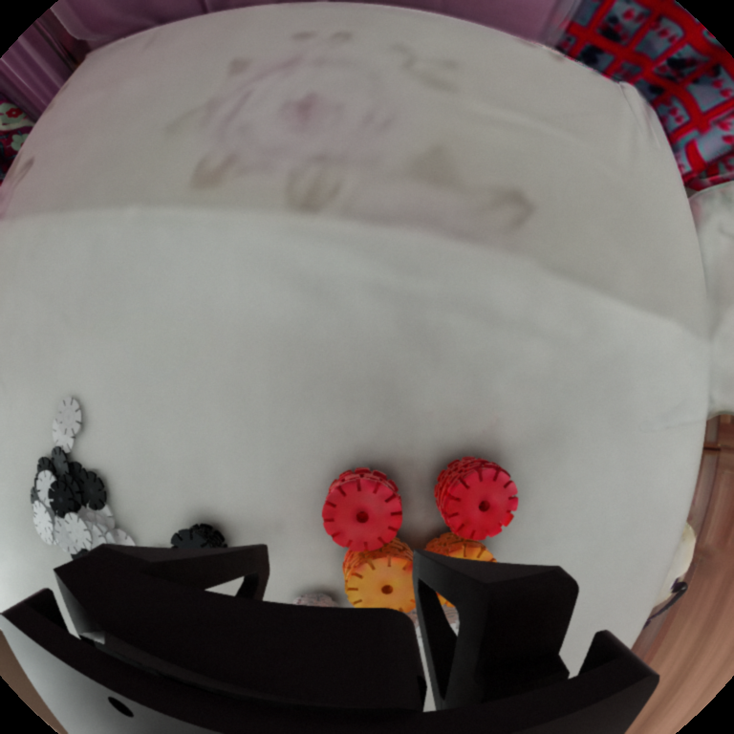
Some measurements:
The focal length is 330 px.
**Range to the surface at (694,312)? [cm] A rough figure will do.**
21 cm

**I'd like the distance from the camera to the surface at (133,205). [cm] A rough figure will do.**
20 cm

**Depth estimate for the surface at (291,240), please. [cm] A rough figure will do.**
20 cm

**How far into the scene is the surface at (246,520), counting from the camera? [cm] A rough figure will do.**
19 cm

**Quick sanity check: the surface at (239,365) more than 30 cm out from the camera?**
no

